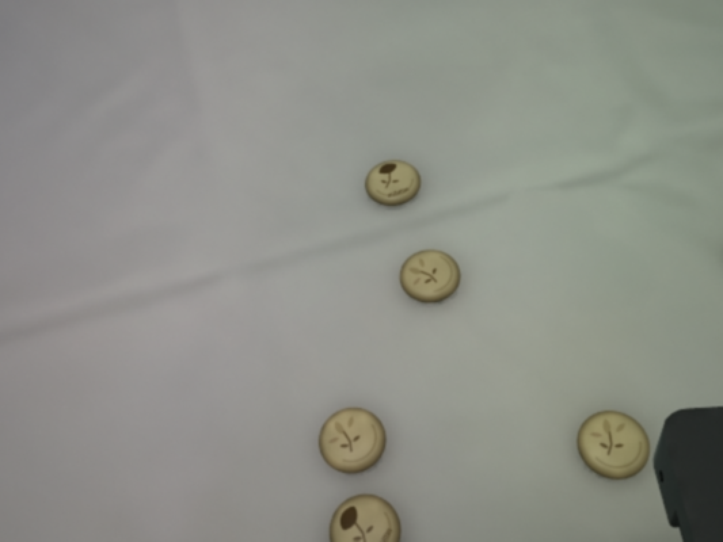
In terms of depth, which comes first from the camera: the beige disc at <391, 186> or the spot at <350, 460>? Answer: Of the beige disc at <391, 186> and the spot at <350, 460>, the one in front from the camera's view is the spot at <350, 460>.
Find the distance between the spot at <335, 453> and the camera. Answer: The distance from the camera to the spot at <335, 453> is 283 millimeters.
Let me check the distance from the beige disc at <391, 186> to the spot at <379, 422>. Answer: The actual distance between the beige disc at <391, 186> and the spot at <379, 422> is close to 108 millimeters.
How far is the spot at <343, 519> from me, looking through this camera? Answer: The range from the camera to the spot at <343, 519> is 270 millimeters.
